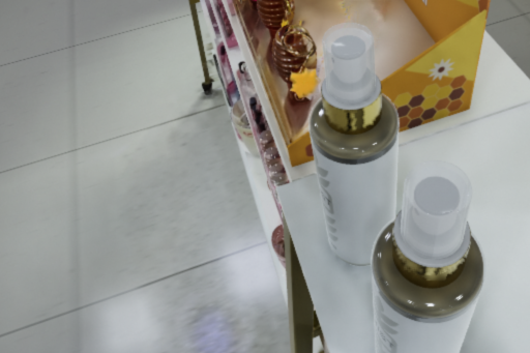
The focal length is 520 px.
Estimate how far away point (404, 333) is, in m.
0.201
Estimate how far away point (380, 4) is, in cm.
44.8
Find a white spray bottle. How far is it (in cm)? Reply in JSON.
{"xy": [412, 316], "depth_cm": 18.4}
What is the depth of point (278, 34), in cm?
34.1
